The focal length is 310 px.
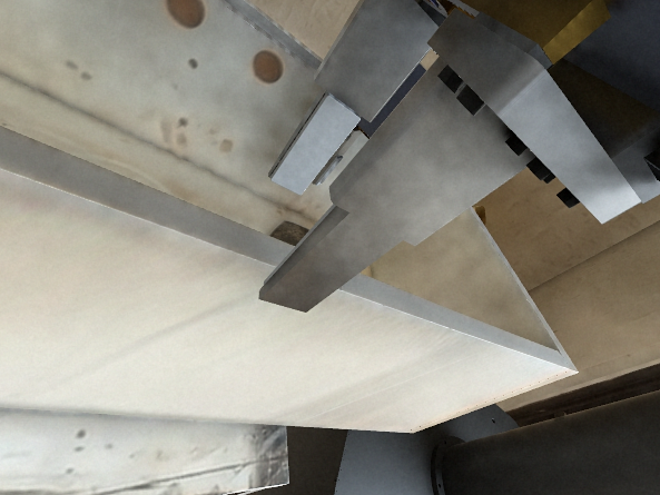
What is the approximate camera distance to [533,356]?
25.3 centimetres

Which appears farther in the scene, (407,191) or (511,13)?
(407,191)

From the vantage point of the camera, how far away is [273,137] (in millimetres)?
452

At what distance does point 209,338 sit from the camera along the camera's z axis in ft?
0.565

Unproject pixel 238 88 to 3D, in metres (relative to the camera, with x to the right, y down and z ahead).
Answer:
(-0.118, -0.206, 0.401)

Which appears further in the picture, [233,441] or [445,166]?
[233,441]

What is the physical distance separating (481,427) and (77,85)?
100.7 cm

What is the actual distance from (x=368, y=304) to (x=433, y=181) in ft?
0.347

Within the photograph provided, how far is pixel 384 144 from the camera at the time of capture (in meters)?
0.061

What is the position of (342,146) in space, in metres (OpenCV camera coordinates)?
(0.015, -0.120, 0.366)

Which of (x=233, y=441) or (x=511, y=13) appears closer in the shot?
(x=511, y=13)

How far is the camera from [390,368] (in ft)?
0.770

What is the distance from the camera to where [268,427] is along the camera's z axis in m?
0.311

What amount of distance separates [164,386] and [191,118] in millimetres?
351

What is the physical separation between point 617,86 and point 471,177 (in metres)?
0.026

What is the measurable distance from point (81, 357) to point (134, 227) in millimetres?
117

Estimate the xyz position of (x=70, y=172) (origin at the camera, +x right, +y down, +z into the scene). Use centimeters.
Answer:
(-8.6, -2.5, 10.2)

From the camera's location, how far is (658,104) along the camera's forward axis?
0.042 m

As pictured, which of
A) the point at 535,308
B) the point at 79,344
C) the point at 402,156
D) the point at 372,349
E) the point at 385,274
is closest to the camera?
the point at 402,156

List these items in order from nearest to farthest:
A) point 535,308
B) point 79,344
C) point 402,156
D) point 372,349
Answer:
point 402,156
point 79,344
point 372,349
point 535,308

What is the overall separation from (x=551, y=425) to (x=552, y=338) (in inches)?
11.39

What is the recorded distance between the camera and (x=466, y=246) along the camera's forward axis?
1.423ft

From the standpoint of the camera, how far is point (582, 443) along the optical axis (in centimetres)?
43.0
